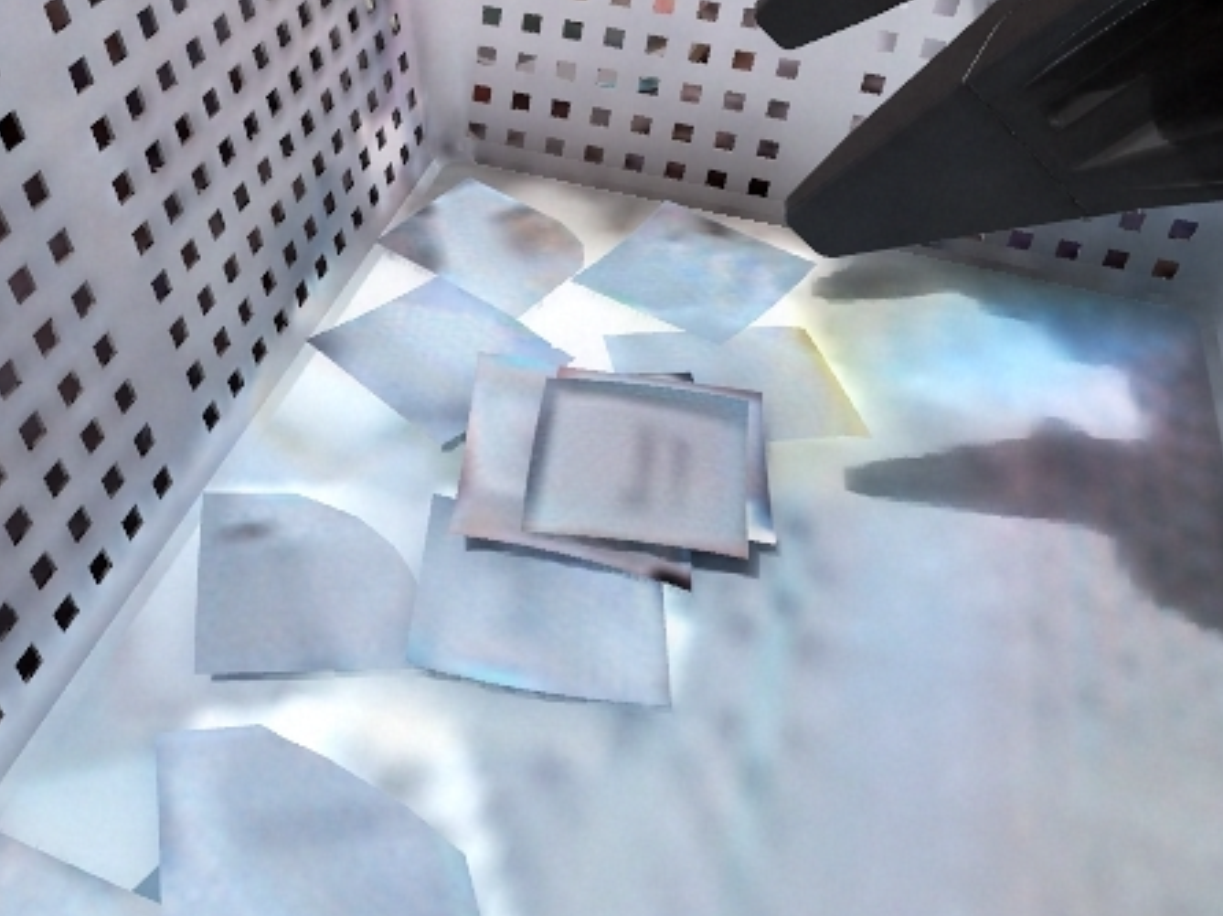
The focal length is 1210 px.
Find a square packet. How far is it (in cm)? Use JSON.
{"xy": [643, 481], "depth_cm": 25.8}
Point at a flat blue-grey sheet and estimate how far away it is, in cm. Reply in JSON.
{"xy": [292, 585], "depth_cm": 24.6}
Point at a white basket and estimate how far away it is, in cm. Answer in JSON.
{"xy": [1057, 456], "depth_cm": 28.4}
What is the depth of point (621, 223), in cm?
35.4
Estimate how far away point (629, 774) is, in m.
0.220
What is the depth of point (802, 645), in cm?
24.2
